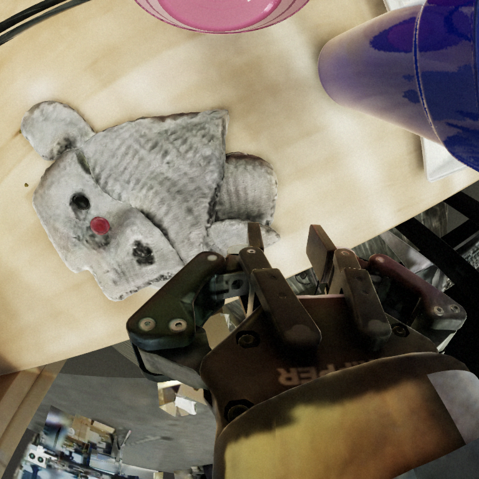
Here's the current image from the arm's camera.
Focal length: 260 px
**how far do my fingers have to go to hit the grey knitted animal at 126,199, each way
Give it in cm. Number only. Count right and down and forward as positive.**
(-11.8, -1.6, 3.9)

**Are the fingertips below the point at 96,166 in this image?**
yes

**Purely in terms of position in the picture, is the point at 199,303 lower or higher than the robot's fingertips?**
lower

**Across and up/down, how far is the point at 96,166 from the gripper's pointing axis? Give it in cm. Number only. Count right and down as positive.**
(-13.9, -4.5)

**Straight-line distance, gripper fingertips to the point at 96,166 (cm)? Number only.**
15.0

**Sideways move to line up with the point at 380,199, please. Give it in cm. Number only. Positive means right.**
11.2

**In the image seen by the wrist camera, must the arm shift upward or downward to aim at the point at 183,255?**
down

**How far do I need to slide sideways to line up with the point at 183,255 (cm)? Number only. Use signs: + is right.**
-7.7

